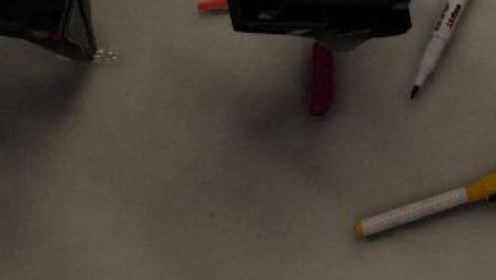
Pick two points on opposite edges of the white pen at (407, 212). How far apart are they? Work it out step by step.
Actual size ≈ 6.6 cm
Opposite edges: (355, 230), (467, 193)
Apparent size = √((467 − 355)² + (230 − 193)²) = 118 px
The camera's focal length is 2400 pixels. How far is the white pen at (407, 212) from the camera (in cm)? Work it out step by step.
Depth = focal length × actual size / apparent size = 2400 × 6.6 / 118 = 134.2 cm
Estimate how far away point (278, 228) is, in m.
1.358
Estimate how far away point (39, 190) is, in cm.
136.8
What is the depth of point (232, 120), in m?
1.383
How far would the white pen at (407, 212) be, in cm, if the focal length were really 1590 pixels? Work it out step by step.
Depth = focal length × actual size / apparent size = 1590 × 6.6 / 118 = 88.9 cm
